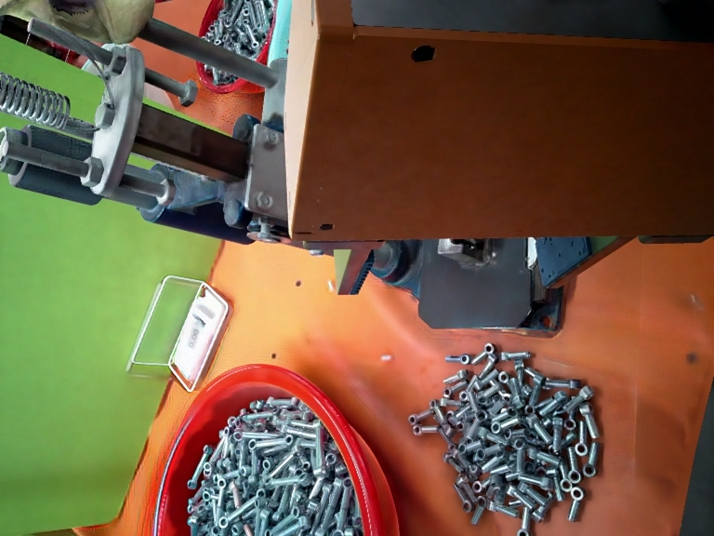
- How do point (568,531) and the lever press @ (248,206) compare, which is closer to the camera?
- the lever press @ (248,206)
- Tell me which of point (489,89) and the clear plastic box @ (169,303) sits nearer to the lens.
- point (489,89)
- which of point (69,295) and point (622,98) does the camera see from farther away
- point (69,295)
